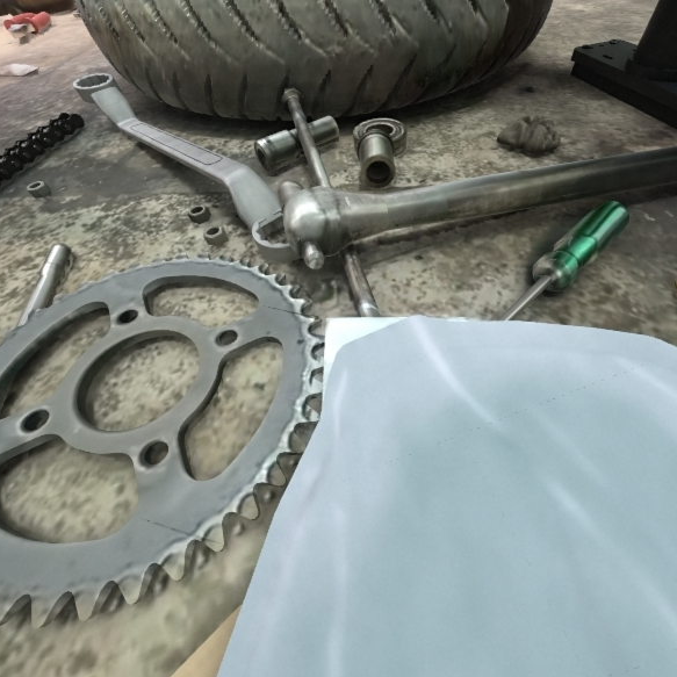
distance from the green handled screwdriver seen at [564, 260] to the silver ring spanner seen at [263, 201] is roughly 205 millimeters
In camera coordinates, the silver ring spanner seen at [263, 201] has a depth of 240 millimeters.
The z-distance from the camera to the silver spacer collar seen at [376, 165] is 275 millimeters.
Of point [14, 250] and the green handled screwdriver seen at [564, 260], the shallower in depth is the green handled screwdriver seen at [564, 260].
